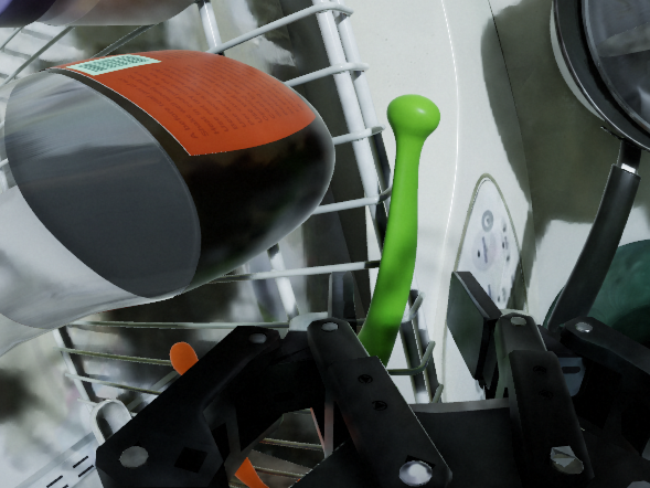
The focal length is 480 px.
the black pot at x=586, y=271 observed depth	12.3 inches
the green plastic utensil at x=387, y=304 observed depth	6.8 inches
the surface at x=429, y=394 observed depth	8.8 inches
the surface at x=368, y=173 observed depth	6.9 inches
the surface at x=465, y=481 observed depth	2.9 inches
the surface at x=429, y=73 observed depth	14.6 inches
